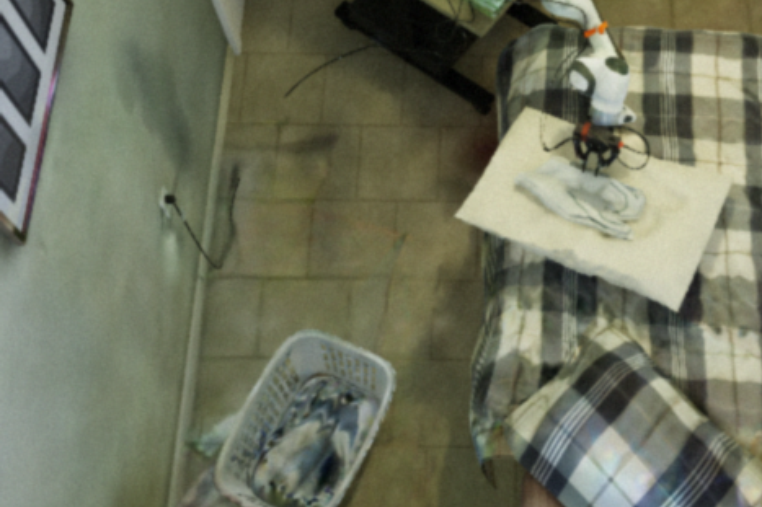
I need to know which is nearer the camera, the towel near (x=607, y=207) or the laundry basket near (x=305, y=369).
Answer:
The towel
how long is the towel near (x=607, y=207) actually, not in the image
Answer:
About 0.35m
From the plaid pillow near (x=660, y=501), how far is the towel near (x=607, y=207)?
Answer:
About 0.86m
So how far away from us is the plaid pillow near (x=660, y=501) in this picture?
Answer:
About 2.92m
